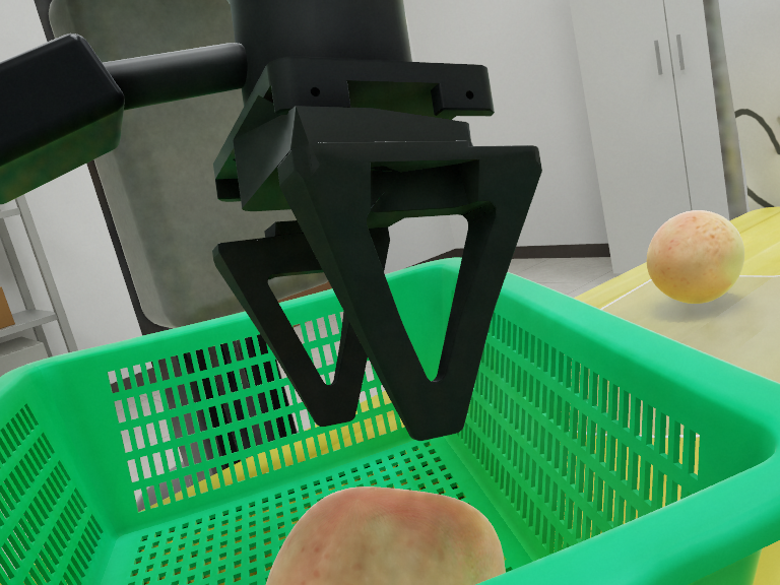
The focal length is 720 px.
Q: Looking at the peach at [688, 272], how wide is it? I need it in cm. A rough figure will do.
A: 7
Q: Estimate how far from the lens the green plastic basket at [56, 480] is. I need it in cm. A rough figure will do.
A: 37
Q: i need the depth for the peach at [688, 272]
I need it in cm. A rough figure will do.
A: 56
